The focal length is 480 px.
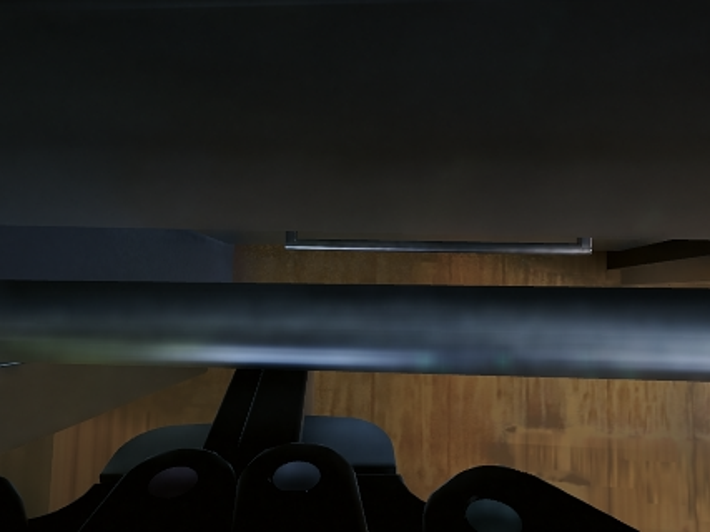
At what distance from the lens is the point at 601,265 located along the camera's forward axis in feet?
2.869

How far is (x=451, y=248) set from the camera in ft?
1.738

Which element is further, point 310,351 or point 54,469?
point 54,469

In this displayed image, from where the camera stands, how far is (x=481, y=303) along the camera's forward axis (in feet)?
0.220

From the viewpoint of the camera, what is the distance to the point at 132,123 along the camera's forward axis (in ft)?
0.247

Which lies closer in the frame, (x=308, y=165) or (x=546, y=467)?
(x=308, y=165)

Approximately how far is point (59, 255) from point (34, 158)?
37.0cm

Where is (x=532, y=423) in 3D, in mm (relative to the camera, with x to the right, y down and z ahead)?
(314, 278, 859)

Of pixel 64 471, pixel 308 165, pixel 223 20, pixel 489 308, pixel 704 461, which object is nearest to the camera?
pixel 223 20

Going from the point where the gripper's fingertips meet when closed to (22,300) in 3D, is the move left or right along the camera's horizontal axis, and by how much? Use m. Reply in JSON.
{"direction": "left", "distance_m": 0.036}

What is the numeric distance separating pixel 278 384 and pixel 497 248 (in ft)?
1.603

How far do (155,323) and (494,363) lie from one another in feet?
0.158

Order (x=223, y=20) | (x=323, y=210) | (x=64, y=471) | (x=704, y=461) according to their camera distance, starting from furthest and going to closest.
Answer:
(x=64, y=471) > (x=704, y=461) > (x=323, y=210) > (x=223, y=20)

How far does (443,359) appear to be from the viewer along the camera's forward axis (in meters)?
0.067

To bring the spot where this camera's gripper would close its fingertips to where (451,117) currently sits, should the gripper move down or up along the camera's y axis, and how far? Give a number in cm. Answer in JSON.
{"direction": "up", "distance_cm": 4.4}

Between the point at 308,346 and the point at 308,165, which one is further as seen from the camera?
the point at 308,165

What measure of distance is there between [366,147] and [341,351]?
0.038 metres

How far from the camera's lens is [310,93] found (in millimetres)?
63

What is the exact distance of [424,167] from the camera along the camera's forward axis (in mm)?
97

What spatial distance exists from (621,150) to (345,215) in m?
0.088

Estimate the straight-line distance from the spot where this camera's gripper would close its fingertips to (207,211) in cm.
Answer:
8.4

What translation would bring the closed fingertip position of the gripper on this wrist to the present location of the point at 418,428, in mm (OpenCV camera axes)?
(127, 270, 775)

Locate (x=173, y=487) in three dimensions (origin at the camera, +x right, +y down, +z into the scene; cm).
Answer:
(-1.8, 2.1, 4.6)

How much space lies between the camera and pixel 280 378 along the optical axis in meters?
0.071

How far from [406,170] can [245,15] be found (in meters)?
0.058

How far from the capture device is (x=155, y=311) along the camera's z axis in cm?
6.8

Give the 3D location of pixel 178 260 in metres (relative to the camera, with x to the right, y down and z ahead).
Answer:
(-0.247, -0.008, 0.662)
